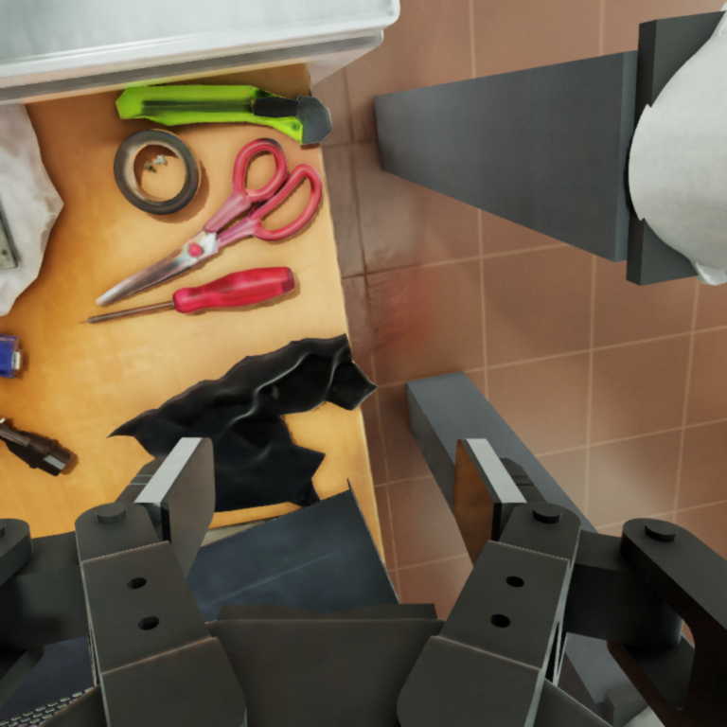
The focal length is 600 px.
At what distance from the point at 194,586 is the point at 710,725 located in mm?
353

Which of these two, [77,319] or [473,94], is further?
[473,94]

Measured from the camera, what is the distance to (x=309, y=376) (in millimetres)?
518

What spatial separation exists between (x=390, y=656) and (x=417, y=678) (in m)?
0.016

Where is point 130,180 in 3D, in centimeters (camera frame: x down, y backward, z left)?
(-13.4, -43.6, 17.0)

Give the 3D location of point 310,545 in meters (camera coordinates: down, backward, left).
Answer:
(0.119, -0.388, 0.034)

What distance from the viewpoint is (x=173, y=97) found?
430 mm

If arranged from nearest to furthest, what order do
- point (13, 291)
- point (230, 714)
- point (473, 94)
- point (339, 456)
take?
point (230, 714) < point (13, 291) < point (339, 456) < point (473, 94)

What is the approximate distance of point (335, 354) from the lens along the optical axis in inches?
20.39

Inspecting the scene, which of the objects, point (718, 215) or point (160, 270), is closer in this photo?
point (718, 215)

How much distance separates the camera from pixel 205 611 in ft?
1.297

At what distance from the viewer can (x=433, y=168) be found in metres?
0.863

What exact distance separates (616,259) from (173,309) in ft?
1.154

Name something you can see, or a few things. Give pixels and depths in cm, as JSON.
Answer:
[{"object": "black rag", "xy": [253, 454], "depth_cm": 52.7}, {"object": "red handled screwdriver", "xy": [279, 279], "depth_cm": 47.6}, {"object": "red scissors", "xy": [193, 248], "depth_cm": 47.1}, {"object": "black tape roll", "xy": [156, 136], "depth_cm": 42.7}, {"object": "green utility knife", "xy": [167, 111], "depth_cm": 43.3}, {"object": "black power cord", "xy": [45, 461], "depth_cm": 50.8}]

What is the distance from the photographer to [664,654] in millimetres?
103

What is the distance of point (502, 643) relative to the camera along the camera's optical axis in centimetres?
7.0

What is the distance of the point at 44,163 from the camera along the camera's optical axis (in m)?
0.441

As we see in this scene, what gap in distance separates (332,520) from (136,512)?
286 mm
